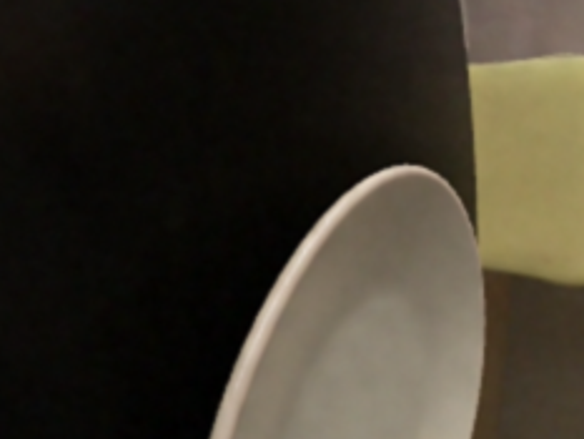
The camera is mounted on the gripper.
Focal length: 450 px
Q: Let me know the depth of the plate at pixel (x=384, y=380).
A) 0.092 m
B) 0.137 m
A: B
Q: Estimate how far from the lens the point at (x=427, y=425) is.
A) 0.084 m
B) 0.041 m
C) 0.171 m
A: C
Q: What distance separates the point at (x=161, y=161) from the camera?
A) 0.028 m
B) 0.079 m
C) 0.047 m
D) 0.133 m
A: B
Q: Estimate the distance from the camera to the point at (x=209, y=247).
A) 0.297 m
B) 0.048 m
C) 0.162 m
D) 0.088 m
A: D
Q: how far is the point at (x=322, y=204) from the plate at pixel (x=384, y=380) in real life
A) 0.115 m
B) 0.063 m
A: B
Q: What's the depth to the point at (x=244, y=8)?
A) 0.095 m
B) 0.047 m
A: A
